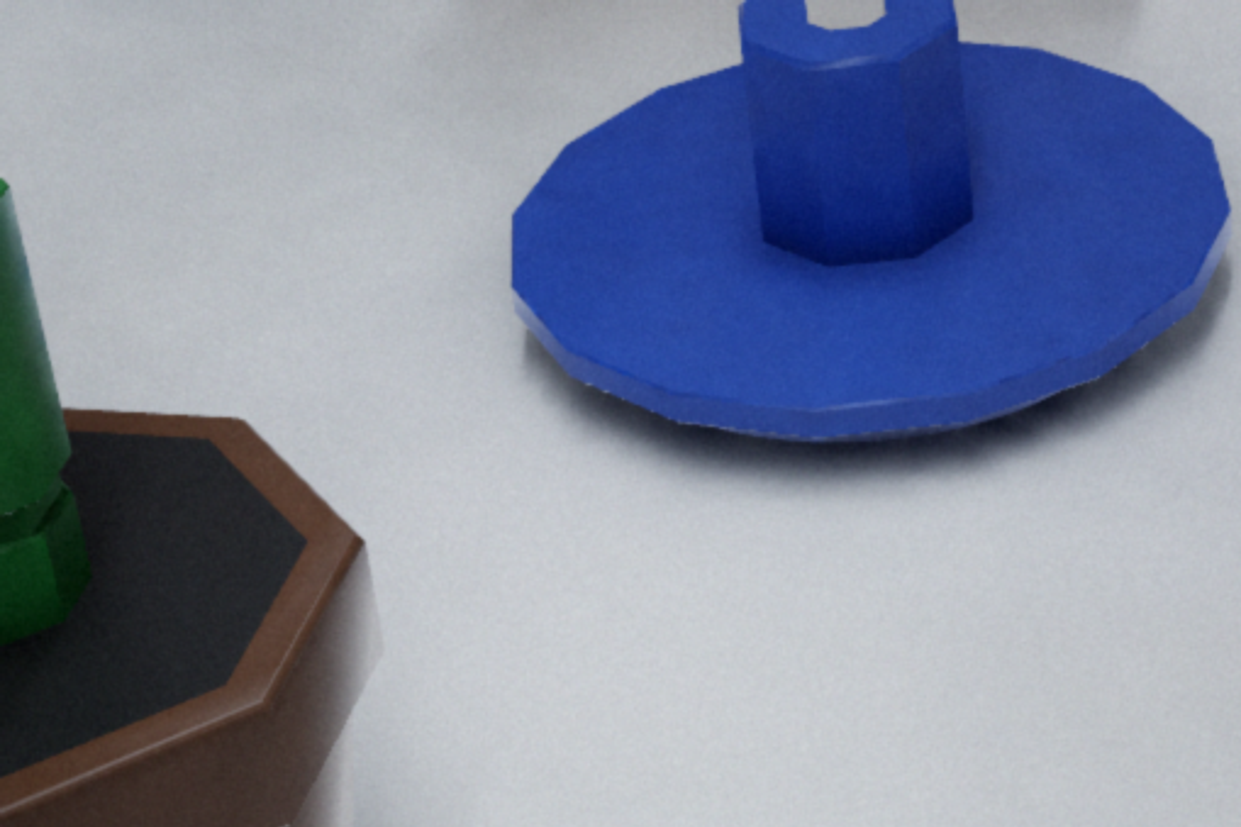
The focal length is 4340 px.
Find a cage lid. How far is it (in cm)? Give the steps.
Pixel: (964, 276)
Edge pixels: (512, 220), (1231, 220)
Size in pixels = 1231 − 512 = 719 px
Physical size ≈ 7.2 cm
Distance from the camera = focal length × physical size / size in pixels = 4340 × 7.2 / 719 = 43.5 cm
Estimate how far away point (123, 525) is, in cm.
34.0
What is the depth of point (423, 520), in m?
0.412
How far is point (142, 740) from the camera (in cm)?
31.6
